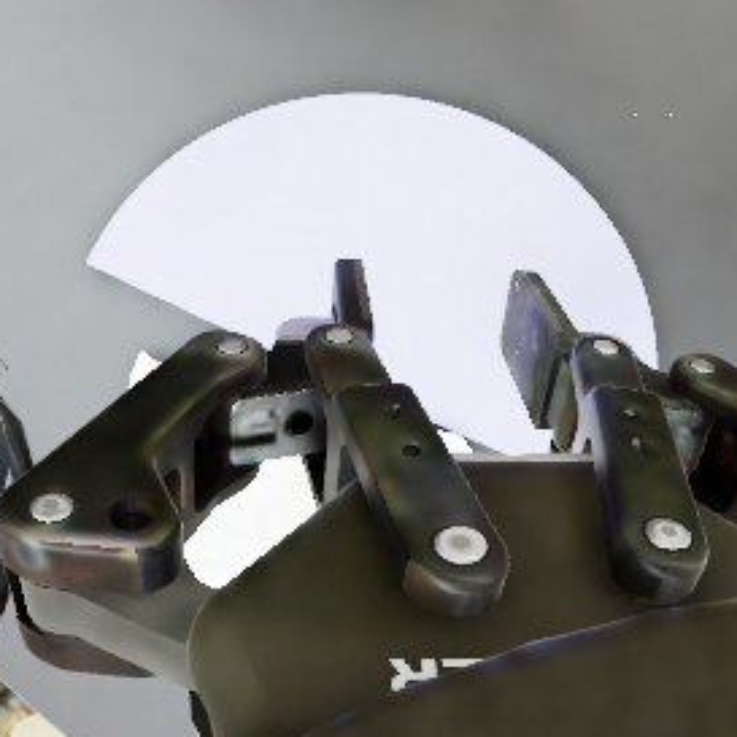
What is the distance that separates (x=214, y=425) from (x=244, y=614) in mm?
53

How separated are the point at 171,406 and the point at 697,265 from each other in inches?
10.53

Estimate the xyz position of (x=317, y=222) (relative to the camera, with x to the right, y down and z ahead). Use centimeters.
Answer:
(-2.0, -5.7, 28.8)

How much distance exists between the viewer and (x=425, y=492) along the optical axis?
0.09m

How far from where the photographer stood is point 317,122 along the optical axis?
27.6 cm

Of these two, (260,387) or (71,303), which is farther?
(71,303)

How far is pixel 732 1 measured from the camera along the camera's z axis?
0.27 m

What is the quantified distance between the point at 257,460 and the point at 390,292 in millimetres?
177

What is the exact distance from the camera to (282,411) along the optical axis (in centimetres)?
12.7

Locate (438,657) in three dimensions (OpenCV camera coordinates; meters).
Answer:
(0.008, 0.031, 0.075)

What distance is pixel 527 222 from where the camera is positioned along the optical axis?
0.956 feet

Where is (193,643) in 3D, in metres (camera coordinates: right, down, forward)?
(-0.018, 0.031, 0.076)

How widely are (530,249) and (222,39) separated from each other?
0.15 meters

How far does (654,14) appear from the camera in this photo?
0.27m

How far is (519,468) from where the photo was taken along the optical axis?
10.5 cm

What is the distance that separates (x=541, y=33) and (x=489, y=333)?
0.407ft

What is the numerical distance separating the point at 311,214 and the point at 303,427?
0.565 ft

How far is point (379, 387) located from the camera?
0.11m

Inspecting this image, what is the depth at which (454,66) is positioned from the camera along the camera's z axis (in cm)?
27.5
